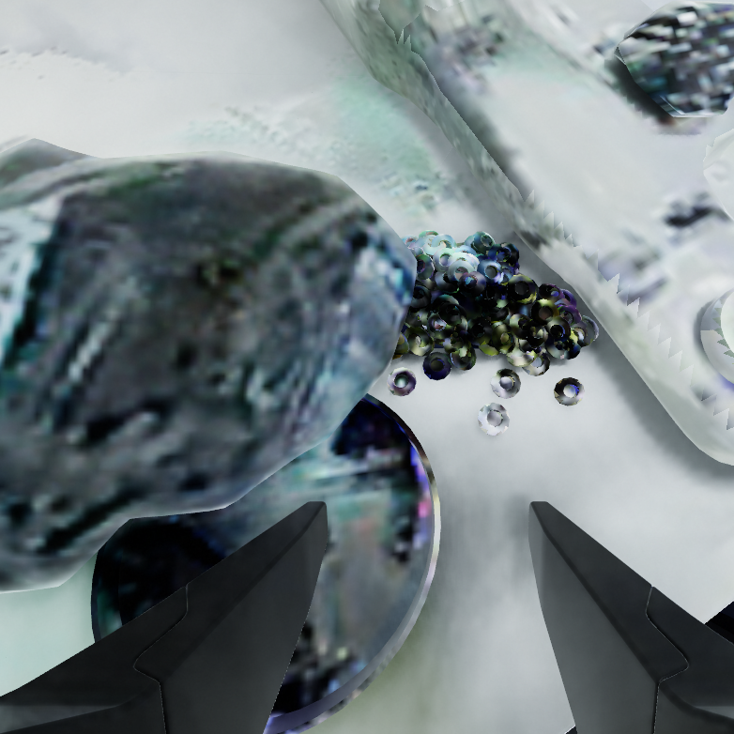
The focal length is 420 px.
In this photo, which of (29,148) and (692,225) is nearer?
(692,225)

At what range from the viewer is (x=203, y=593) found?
0.076 metres

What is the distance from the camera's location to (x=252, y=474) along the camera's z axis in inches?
4.53

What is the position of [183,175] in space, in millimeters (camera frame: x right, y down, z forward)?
(-49, -57, 125)

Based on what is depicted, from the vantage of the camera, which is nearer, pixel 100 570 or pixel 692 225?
pixel 692 225

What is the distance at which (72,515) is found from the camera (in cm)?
11.1

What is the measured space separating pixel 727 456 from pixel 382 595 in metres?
0.104

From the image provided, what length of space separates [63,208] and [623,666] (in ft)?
0.504

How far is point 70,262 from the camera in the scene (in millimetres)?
111

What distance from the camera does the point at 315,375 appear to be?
0.114m

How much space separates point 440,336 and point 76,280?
0.091 metres

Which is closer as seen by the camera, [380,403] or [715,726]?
[715,726]

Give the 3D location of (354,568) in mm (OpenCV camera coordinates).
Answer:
(0, 53, 127)

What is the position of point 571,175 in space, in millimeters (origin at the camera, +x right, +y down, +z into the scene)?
(67, -62, 117)

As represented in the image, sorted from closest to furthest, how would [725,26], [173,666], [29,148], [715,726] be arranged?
[715,726], [173,666], [725,26], [29,148]

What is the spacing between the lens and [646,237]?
0.108 metres

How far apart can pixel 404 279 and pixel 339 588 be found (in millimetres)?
86

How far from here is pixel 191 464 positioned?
0.110 meters

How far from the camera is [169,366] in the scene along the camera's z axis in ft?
0.346

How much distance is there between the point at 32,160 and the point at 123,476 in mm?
116

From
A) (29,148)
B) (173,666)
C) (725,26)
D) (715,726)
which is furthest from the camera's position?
(29,148)

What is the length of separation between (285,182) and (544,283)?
0.283 feet

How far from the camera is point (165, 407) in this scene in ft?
0.350
